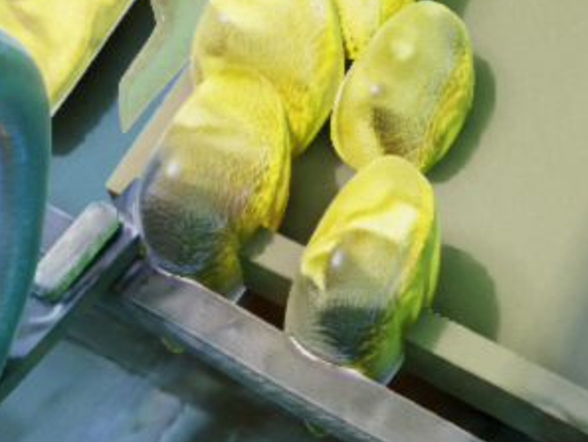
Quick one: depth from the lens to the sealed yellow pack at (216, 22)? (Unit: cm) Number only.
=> 69.8
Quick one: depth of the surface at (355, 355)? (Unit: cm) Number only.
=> 66.9
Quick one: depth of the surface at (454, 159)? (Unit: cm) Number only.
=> 75.8
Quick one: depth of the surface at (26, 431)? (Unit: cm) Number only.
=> 74.7
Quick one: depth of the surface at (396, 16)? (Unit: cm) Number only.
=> 75.4
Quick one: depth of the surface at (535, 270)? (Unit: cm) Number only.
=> 73.5
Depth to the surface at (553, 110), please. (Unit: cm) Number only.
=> 78.2
